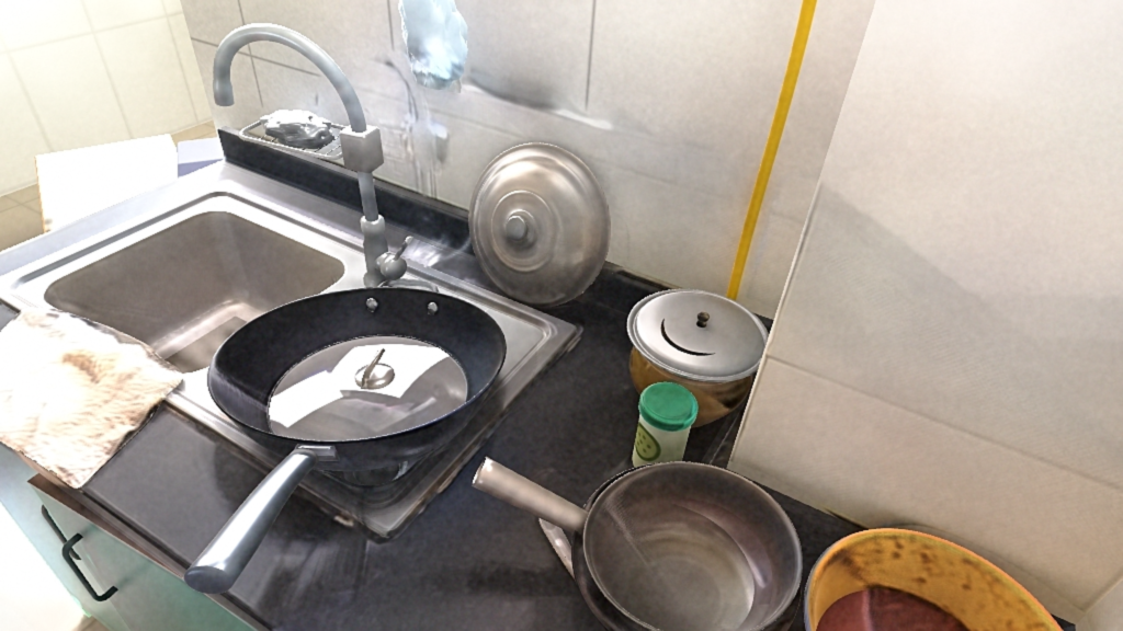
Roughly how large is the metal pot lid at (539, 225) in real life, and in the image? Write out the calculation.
Actual size ≈ 23.3 cm
Opposite edges: (513, 147), (565, 302)
Size in the image = sqrt((565 - 513)^2 + (302 - 147)^2) = 163 px
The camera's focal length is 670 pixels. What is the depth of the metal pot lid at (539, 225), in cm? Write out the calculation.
Distance from the camera = focal length * actual size / size in the image = 670 * 23.3 / 163 = 95.8 cm
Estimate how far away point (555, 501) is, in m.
0.626
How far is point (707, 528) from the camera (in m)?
0.677
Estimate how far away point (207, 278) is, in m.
1.215
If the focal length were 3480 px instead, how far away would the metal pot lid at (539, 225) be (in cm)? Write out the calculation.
Distance from the camera = focal length * actual size / size in the image = 3480 * 23.3 / 163 = 497.4 cm
